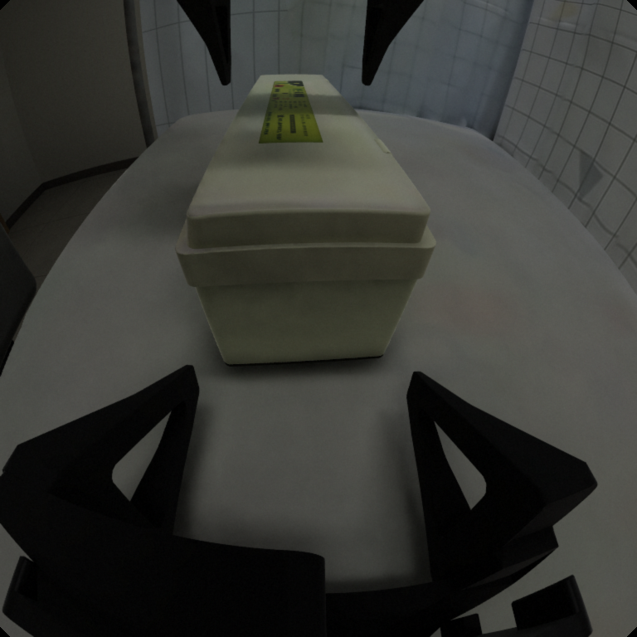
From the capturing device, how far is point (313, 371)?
0.152 metres

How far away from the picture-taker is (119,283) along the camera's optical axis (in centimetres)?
18.4

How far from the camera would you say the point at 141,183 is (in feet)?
0.909

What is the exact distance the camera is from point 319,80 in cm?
24.9

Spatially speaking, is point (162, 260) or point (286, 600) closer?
point (286, 600)

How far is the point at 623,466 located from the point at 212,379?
264 millimetres

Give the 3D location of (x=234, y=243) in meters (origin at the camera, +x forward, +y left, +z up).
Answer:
(0.089, 0.026, 0.023)

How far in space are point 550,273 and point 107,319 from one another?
0.351 meters

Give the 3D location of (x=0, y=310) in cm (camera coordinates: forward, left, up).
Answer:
(19.2, 32.8, 0.8)

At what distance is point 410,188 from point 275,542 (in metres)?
0.145

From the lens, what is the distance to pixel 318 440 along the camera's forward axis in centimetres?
13.0

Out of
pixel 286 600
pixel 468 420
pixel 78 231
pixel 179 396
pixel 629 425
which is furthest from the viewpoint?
pixel 78 231

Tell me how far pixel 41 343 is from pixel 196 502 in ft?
0.509

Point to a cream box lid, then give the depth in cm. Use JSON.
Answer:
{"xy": [320, 201], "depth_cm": 8.5}

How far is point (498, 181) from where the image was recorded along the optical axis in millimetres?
331

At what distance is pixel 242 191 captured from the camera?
88mm

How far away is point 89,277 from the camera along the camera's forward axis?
18.7cm

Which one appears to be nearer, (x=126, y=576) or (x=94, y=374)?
(x=126, y=576)
